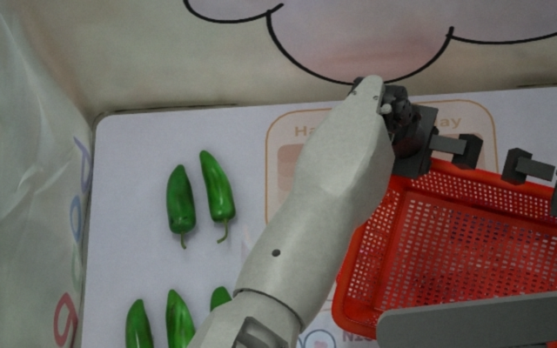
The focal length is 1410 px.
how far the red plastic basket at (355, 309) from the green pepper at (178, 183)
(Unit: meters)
0.35m
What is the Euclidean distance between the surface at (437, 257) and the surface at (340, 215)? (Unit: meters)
0.41m
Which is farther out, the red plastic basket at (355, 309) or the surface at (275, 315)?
the red plastic basket at (355, 309)
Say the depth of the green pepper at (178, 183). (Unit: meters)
2.16m
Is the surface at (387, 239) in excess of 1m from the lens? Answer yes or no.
yes
